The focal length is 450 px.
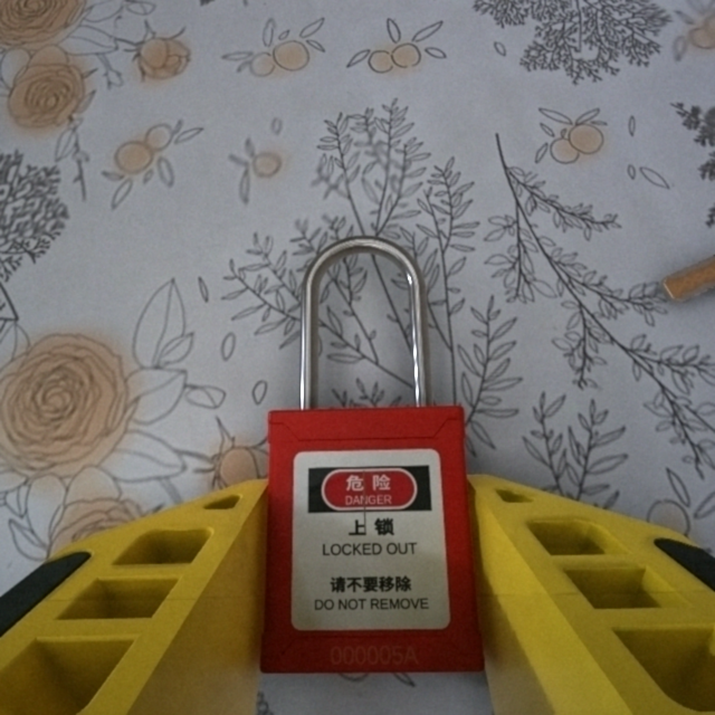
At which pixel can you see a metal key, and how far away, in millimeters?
(705, 269), 117 millimeters

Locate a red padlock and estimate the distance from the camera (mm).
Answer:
[372,541], 82 mm

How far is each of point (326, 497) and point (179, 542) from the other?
26 millimetres

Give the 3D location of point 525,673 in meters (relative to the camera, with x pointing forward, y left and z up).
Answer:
(0.062, -0.023, -0.043)

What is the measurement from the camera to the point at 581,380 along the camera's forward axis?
0.115 metres

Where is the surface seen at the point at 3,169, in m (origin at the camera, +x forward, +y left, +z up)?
(0.145, 0.112, 0.060)

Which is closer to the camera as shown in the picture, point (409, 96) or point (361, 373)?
point (361, 373)

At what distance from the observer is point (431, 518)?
82 mm

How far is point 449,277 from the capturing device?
12.5cm

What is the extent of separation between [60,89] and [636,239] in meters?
0.186

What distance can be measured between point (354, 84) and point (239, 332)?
0.289 ft

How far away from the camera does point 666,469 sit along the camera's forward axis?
0.108 metres

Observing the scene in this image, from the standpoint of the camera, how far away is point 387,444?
0.086m

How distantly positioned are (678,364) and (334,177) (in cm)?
10.6

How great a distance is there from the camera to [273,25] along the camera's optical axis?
0.154 m

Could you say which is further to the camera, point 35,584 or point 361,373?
point 361,373

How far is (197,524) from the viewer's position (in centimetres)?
7.3

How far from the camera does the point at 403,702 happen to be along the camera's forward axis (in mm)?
98

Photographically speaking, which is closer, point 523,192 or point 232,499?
point 232,499
